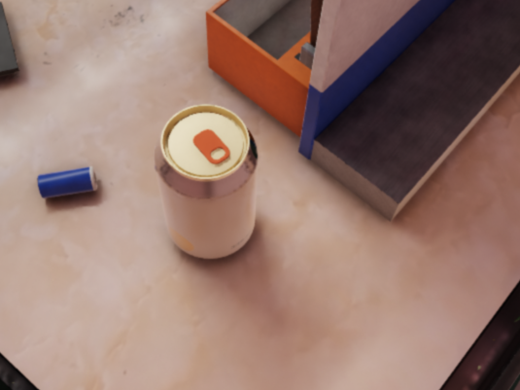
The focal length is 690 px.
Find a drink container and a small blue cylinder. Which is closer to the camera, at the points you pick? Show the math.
Drink container: at (220, 214), depth ≈ 44.9 cm
Small blue cylinder: at (70, 187), depth ≈ 51.7 cm
Comparison: 44.9 < 51.7
Closer to the camera: drink container
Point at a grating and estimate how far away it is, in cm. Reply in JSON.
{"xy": [7, 57], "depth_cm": 56.0}
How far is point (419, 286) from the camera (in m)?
0.53
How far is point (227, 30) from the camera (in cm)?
52.9
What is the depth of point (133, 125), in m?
0.56
